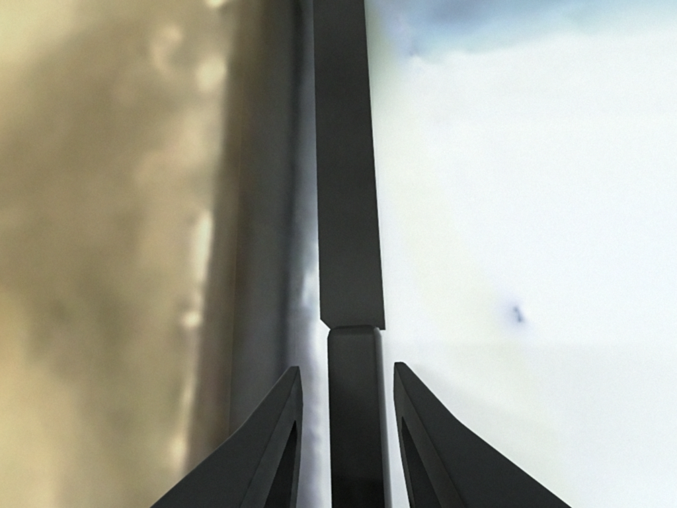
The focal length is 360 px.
closer to camera: point column 325, row 119 or point column 119, row 159?

Point column 119, row 159

closer to camera: point column 291, row 145 or point column 280, row 469?

Point column 280, row 469

closer to camera: point column 174, row 446 or point column 344, row 151?

Point column 174, row 446

What depth would a depth sensor at the camera report for the black knife at column 337, row 166?

5.6 inches

